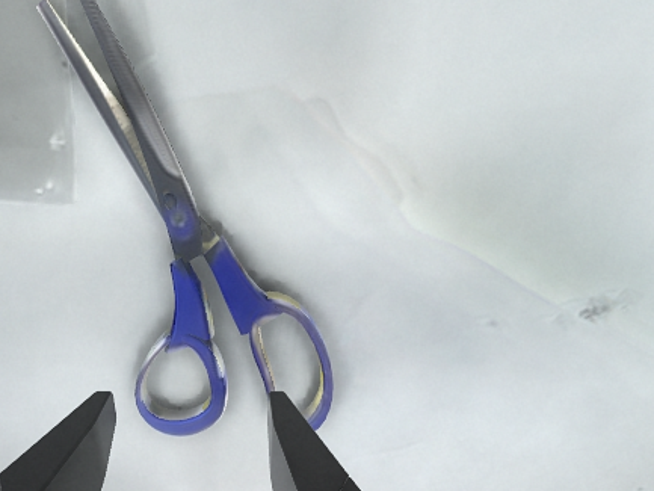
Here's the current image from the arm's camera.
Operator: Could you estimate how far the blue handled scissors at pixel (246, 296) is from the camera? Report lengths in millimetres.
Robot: 180mm
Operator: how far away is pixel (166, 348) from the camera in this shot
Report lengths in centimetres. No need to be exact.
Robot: 18cm
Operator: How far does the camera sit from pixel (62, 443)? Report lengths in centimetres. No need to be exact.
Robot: 8cm
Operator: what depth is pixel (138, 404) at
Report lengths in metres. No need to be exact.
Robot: 0.19m
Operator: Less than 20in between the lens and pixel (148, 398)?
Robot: yes
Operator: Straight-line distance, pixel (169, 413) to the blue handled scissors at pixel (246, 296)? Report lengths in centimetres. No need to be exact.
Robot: 7cm
